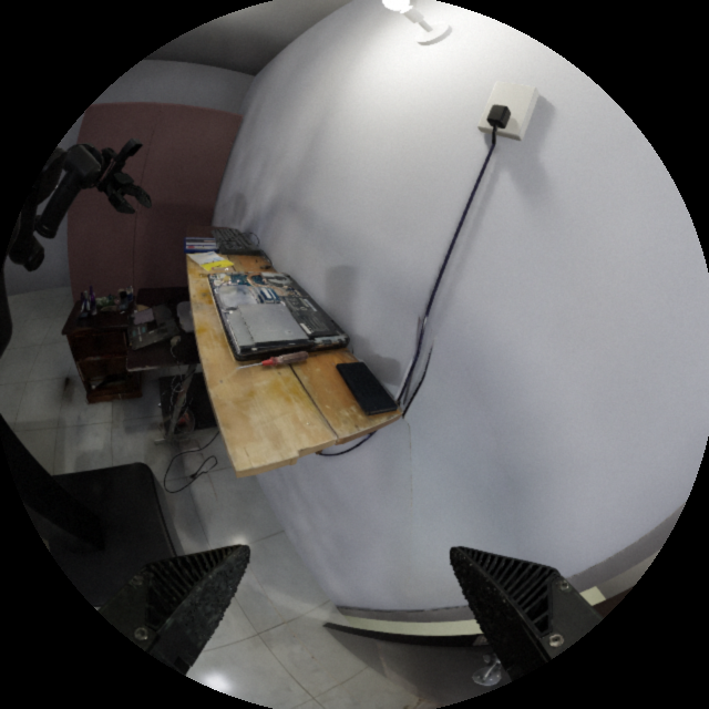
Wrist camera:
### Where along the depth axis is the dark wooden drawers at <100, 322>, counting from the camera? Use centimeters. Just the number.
83.7

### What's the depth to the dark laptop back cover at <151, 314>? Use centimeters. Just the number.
90.8

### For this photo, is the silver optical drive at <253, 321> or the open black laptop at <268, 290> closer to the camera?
silver optical drive

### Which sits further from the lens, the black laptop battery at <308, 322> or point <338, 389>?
black laptop battery at <308, 322>

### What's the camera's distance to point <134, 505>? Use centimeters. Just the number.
57.2

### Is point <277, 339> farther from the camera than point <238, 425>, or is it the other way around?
point <277, 339>

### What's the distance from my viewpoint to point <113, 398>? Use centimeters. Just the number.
106.8

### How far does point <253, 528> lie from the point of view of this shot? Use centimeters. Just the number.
98.1

